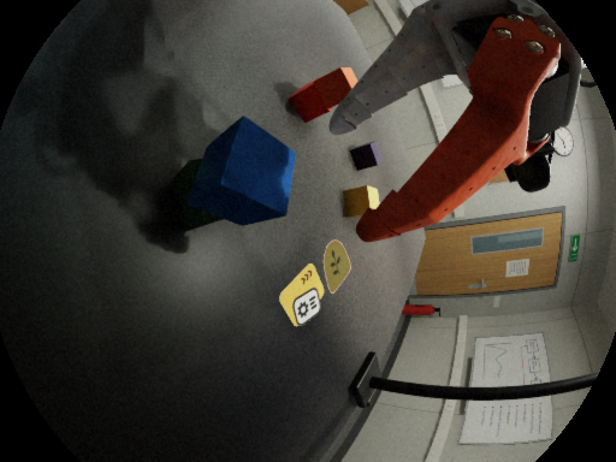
### If I'm looking through this camera, how far away is the red cube at (306, 95)? Tell me briefly.
The depth is 17.4 cm.

### For this image, determine the depth of the blue cube at (247, 154). Tell me briefly.
I'd say 7.1 cm.

### Is distance camera to the purple cube at (373, 154) smaller than 37 cm? (Y/N)
Y

### Tell me if the green cube at (178, 182) is beyond 20 cm from the camera. (Y/N)
N

### At what distance from the camera does pixel (243, 144) appear? Tell me briefly.
Close to 7.0 cm.

### What distance is pixel (87, 125) from the camera at? Tell me briefly.
6.2 cm.

### distance from camera to pixel (321, 265)? Tell me briefly.
Estimated at 19.5 cm.

### Compute the depth of pixel (160, 247) in camera coordinates. Tell me briefly.
Maybe 9.5 cm.

